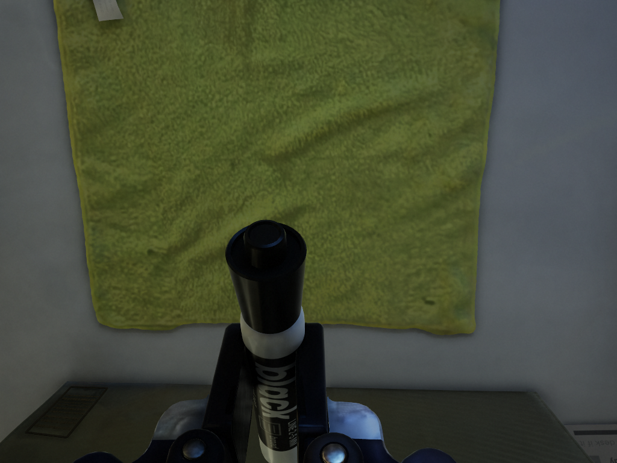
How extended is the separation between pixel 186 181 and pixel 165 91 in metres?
0.077

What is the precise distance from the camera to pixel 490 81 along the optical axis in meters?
0.380

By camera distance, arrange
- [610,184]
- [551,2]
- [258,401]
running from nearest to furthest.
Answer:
1. [258,401]
2. [551,2]
3. [610,184]

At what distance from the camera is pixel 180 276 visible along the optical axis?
418mm

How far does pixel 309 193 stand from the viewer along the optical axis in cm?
40.1

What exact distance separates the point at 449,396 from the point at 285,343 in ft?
1.212

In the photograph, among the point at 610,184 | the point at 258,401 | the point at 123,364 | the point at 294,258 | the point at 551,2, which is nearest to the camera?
the point at 294,258

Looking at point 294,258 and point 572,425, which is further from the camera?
point 572,425

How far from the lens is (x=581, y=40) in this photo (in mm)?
377

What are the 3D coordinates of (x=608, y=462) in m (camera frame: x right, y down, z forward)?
(0.301, 0.232, 0.459)

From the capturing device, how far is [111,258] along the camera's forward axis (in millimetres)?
413

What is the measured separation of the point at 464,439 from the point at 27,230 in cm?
42.2

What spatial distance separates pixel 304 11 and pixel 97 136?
203 millimetres

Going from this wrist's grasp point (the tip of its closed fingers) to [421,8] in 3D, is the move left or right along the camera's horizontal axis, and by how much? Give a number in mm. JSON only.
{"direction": "right", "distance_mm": 101}

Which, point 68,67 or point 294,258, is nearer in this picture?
point 294,258

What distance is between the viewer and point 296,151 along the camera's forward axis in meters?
0.393

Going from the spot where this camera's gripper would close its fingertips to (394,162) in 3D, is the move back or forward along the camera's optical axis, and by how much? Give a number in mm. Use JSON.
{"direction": "forward", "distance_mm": 258}

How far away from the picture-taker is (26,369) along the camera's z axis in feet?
1.449

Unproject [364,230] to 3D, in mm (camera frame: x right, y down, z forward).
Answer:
(50, -1, 408)

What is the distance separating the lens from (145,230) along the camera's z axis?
408mm

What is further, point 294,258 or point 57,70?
point 57,70

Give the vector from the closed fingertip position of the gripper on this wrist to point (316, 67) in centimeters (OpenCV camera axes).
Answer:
(1.6, -17.0, 24.1)

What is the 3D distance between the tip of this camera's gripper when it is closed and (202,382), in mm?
340

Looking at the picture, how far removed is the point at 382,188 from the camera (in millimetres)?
400

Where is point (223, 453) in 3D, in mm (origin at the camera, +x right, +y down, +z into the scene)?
(-18, 46, 95)

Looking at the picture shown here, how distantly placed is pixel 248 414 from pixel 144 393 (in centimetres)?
34.8

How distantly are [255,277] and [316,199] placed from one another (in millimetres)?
309
